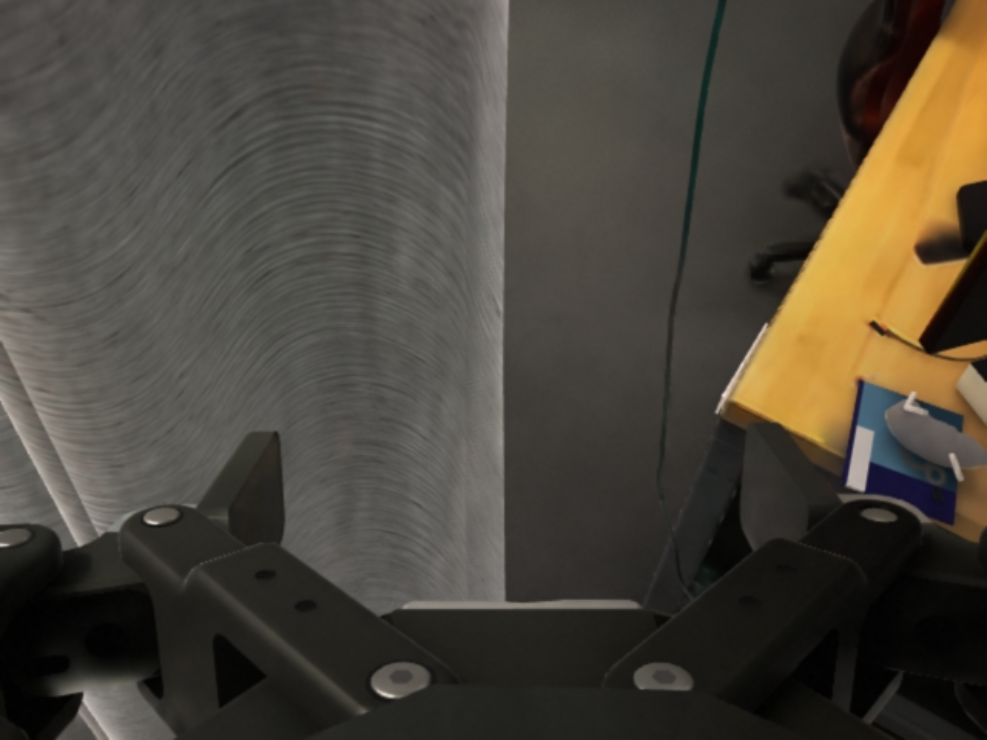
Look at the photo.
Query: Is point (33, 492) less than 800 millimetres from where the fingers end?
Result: yep
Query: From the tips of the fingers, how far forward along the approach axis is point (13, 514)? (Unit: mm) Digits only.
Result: 285
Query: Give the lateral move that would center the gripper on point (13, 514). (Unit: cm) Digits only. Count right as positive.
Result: -25.1
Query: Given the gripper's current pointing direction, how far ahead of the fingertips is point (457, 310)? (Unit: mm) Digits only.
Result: 135
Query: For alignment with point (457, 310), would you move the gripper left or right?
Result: left
